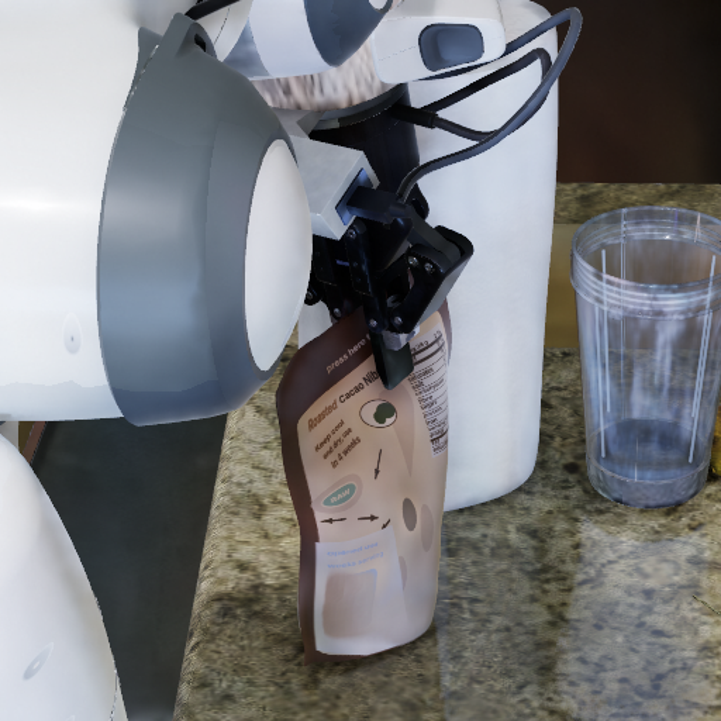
Give me the range from the camera to the brown pouch at [376, 434]. A rough figure will do. Tell me briefly.
1.3 meters.

Give me the range from the camera to pixel [706, 513]. A rough figure will do. Tell me briefly.
1.5 meters.

Give me the range from the camera to the clear cup at [642, 458]. A rough figure will do. Tell me briefly.
1.5 meters.

Give me the range from the camera to pixel [4, 19]. A rough figure will do. Tell me briefly.
0.8 meters.

Give me the range from the camera to pixel [425, 33]. A rough figure will do. Tell me briefly.
1.2 meters.

Give me the range from the camera to pixel [325, 66]. A rough figure will do. Tell me briefly.
1.1 meters.

